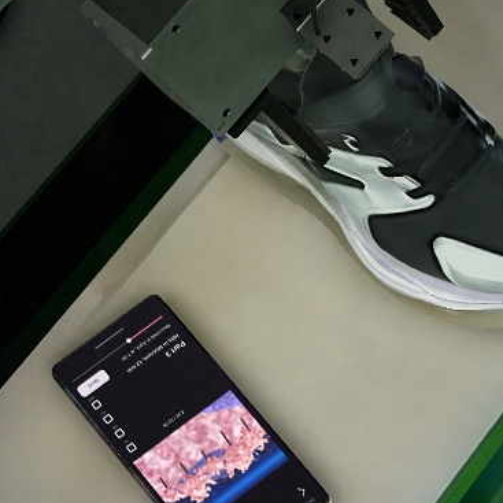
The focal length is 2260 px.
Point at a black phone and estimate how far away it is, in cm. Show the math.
Pixel: (254, 473)
Edge pixels: (137, 482), (245, 394)
Apparent span = √((245 − 137)² + (482 − 394)²) = 139 px
Actual span ≈ 7.6 cm
Depth = focal length × actual span / apparent span = 2260 × 7.6 / 139 = 123.6 cm
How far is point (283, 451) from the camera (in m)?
1.22
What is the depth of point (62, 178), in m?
1.88
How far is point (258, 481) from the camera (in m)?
1.21
